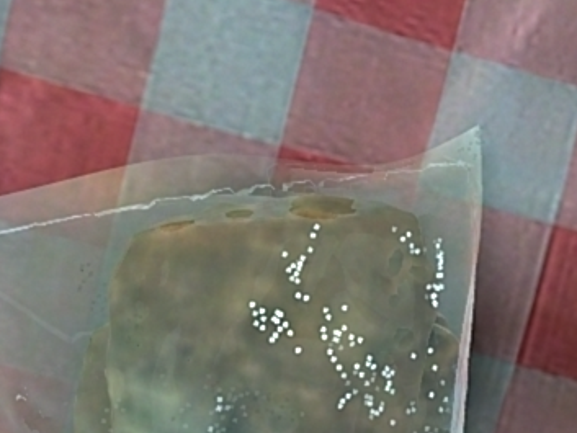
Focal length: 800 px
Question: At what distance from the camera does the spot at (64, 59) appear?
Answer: Around 17.0 cm.

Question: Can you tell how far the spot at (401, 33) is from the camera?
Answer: Around 16.8 cm.

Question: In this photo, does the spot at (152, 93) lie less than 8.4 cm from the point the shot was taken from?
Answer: No.

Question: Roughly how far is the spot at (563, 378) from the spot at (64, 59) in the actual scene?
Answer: Around 12.6 cm.

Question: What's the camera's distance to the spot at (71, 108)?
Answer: Around 17.1 cm.

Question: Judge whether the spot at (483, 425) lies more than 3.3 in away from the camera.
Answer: Yes.

